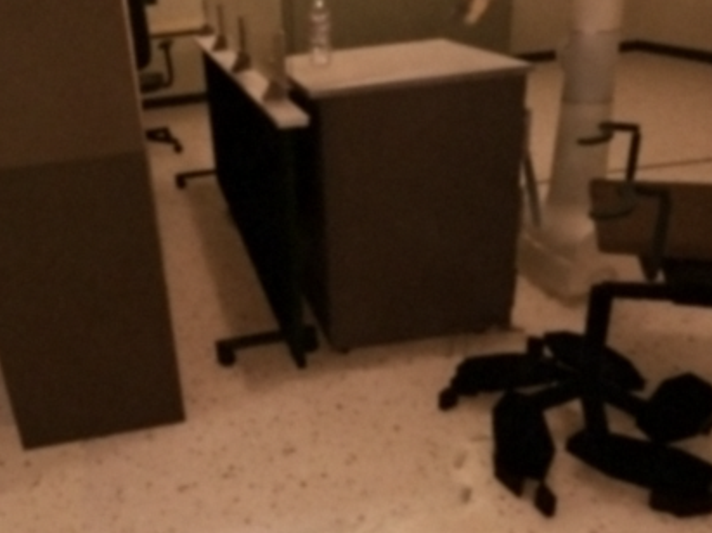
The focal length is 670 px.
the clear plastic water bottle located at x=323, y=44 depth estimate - 1.98 meters.
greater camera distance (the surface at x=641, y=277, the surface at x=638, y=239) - The surface at x=641, y=277.
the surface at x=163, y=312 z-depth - 1.69 meters.
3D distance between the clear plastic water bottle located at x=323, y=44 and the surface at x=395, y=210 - 0.55 meters.
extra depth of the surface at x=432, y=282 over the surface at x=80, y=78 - 0.66 meters.
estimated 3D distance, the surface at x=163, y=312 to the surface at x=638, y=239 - 1.17 meters.
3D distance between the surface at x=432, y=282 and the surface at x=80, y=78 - 1.15 meters.
